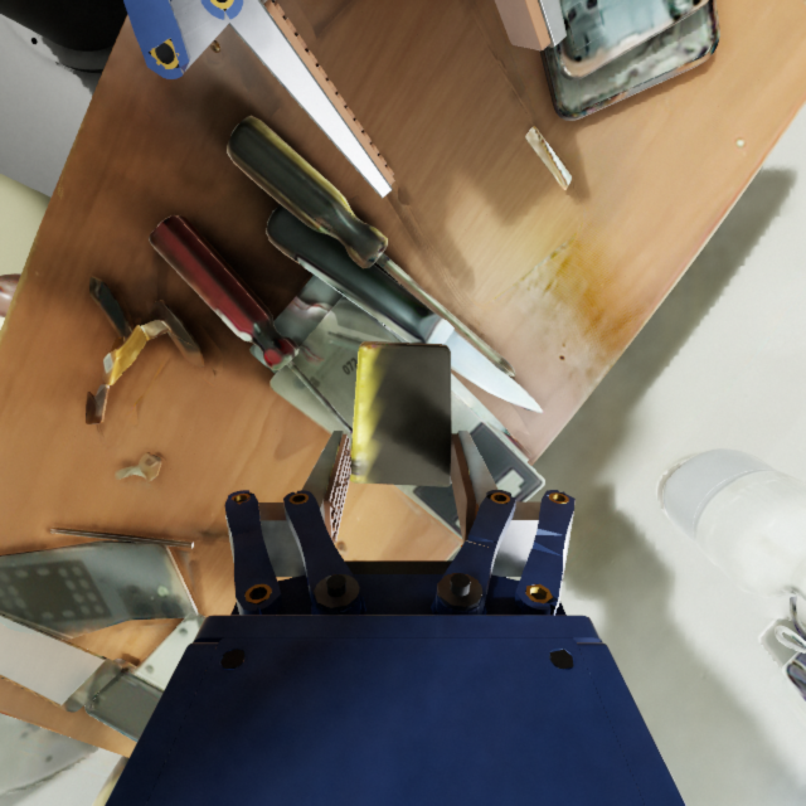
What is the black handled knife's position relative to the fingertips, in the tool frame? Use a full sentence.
To bring the fingertips to the black handled knife, the gripper must move 0.1 centimetres to the right, 6.1 centimetres up and 3.5 centimetres forward.
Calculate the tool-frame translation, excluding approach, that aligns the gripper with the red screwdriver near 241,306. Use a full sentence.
Aligning the claw with the red screwdriver near 241,306 in the end effector's frame takes 7.5 centimetres to the left and 6.1 centimetres up.
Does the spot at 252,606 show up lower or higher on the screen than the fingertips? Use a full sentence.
In the image, the spot at 252,606 appears lower than the fingertips.
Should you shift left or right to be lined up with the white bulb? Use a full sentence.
In the photo, the white bulb is found to the right of the gripper.
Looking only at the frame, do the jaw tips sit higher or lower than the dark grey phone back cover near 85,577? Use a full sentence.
The jaw tips are higher in the frame.
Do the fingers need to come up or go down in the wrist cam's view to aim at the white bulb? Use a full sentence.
In this camera frame, the fingers aim at the white bulb once they move down.
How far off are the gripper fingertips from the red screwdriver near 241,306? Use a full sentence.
The separation between the fingertips and the red screwdriver near 241,306 measures 10.1 centimetres.
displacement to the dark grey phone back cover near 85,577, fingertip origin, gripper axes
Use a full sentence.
In the end effector's own frame, reaching the dark grey phone back cover near 85,577 takes a move of 20.1 centimetres to the left, 11.2 centimetres down and 4.3 centimetres forward.
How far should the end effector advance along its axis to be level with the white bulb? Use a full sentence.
The remaining forward travel before the fingers are even with the white bulb is 3.5 centimetres.
